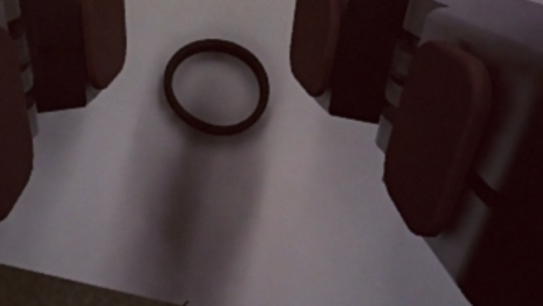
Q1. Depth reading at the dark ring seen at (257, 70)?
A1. Around 193 mm.

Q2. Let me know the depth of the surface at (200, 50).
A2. It's roughly 192 mm from the lens.

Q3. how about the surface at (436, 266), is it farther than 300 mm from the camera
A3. no

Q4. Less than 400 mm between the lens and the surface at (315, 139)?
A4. yes

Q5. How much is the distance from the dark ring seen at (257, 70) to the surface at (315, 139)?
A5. Best guess: 41 mm.

